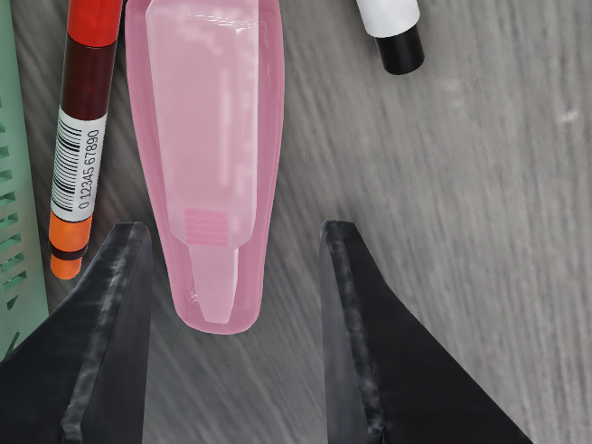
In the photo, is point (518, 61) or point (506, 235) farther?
point (506, 235)

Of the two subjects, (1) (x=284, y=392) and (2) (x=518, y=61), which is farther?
(1) (x=284, y=392)

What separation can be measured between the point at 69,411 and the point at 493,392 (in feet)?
0.453

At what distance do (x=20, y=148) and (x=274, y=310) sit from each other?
74 millimetres

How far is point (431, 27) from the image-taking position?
0.159 meters

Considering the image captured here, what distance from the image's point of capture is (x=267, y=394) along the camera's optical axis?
0.241 meters

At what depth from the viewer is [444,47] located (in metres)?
0.162

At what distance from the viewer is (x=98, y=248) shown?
8.23 inches

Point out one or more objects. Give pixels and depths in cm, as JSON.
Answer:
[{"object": "slim orange-tipped cylinder", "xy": [87, 118], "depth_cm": 16.9}]

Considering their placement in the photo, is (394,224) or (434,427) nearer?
(434,427)

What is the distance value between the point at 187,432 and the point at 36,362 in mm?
135

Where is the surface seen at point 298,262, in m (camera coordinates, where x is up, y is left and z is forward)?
(-0.010, -0.001, 0.204)

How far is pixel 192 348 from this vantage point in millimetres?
231

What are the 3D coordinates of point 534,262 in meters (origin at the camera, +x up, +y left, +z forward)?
(-0.009, -0.054, 0.195)

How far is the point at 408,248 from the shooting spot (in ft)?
0.646

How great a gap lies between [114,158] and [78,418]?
82 mm

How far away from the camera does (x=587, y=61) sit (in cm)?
16.0

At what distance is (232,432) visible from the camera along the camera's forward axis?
10.06 inches
